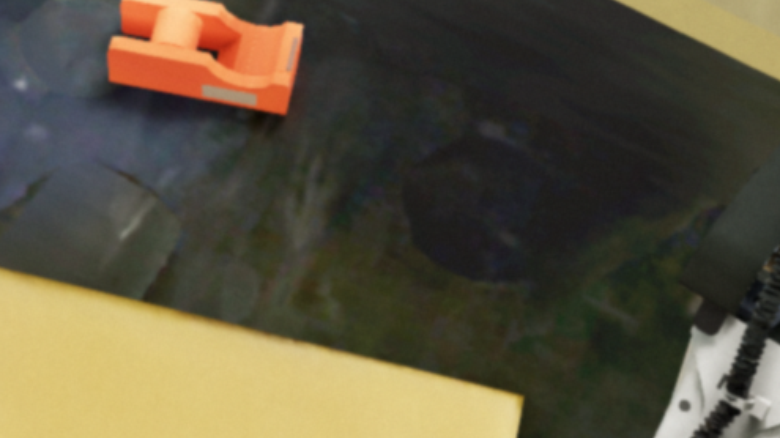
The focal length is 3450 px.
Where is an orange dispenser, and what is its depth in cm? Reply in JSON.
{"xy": [126, 52], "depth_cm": 179.7}
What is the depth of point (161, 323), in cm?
171.1
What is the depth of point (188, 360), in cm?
170.6
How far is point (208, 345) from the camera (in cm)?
171.1
